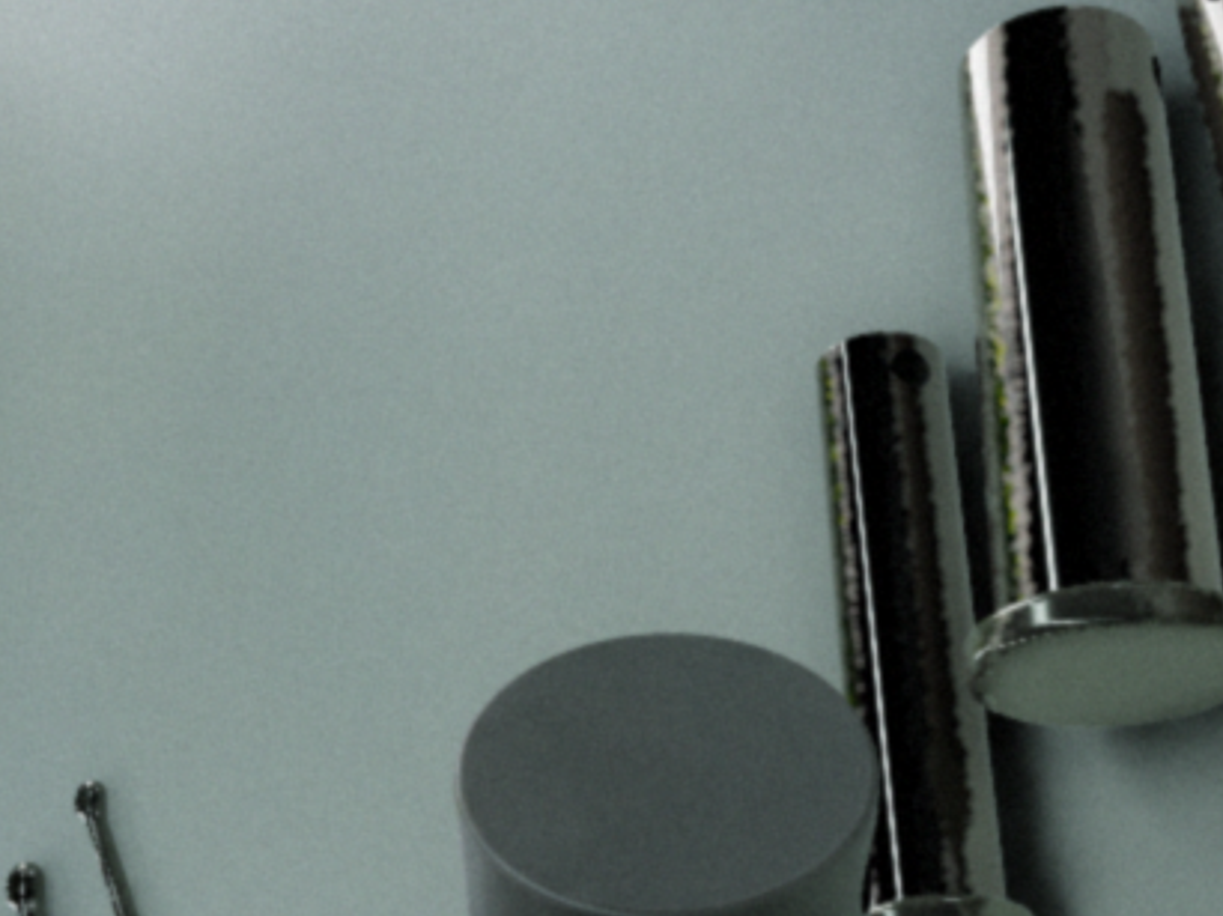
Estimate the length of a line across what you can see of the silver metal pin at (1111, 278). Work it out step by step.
Actual span ~ 6.7 cm
Endpoints: (1110, 9), (1114, 724)
Span in the image = sqrt((1114 - 1110)**2 + (724 - 9)**2) = 715 px
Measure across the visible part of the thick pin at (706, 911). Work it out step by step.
Actual span ~ 1.8 cm
Endpoints: (466, 911), (871, 911)
Span in the image = 871 - 466 = 405 px
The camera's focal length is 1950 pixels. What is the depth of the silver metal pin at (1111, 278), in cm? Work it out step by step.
Distance = focal length * actual span / span in the image = 1950 * 6.7 / 715 = 18.3 cm
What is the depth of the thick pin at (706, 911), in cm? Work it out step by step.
Distance = focal length * actual span / span in the image = 1950 * 1.8 / 405 = 8.7 cm
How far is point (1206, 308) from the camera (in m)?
0.185
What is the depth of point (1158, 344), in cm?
17.0
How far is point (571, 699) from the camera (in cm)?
9.3
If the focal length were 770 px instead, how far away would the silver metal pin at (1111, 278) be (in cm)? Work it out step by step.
Distance = focal length * actual span / span in the image = 770 * 6.7 / 715 = 7.2 cm
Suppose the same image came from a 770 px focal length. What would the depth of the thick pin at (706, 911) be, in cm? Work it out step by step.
Distance = focal length * actual span / span in the image = 770 * 1.8 / 405 = 3.4 cm
